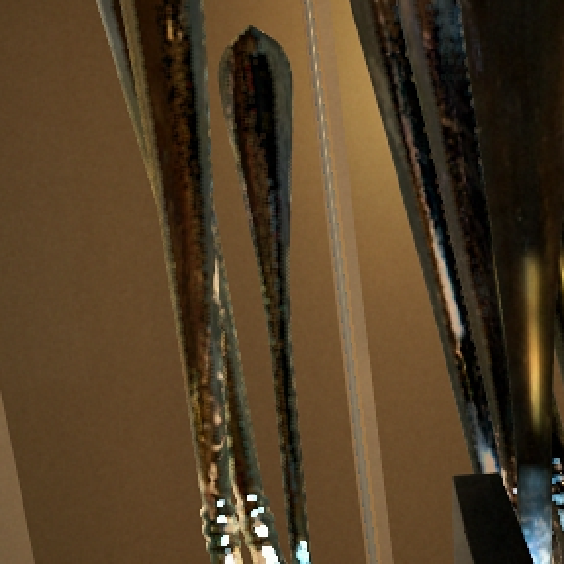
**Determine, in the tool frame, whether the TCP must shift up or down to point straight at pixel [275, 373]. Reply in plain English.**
In the gripper's own frame, pointing straight at pixel [275, 373] requires the gripper to move up.

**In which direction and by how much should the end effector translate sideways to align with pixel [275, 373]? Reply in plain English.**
0.043 m left to line up with pixel [275, 373].

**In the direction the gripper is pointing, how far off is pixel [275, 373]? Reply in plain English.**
0.033 m or so.

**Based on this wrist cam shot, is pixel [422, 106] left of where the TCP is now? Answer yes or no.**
yes

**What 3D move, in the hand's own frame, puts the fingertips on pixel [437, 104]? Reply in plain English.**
You'd move 0.016 m left, 0.064 m up and 0.017 m forward.

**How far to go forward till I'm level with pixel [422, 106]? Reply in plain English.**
Pixel [422, 106]: 0.019 m.

